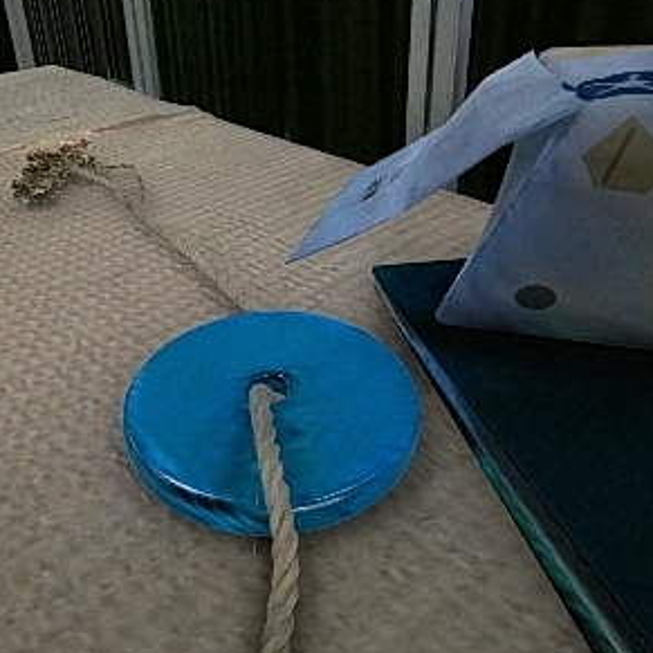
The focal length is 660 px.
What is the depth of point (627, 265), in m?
0.23
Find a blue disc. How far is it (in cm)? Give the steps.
Position in the image: (180, 418)
Endpoints: (121, 424), (419, 424)
Size in pixels = 419 - 121 = 298 px
Actual size ≈ 9.9 cm
Distance from the camera = focal length · actual size / size in pixels = 660 · 9.9 / 298 = 21.9 cm
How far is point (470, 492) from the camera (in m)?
0.21
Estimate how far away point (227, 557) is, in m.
0.19
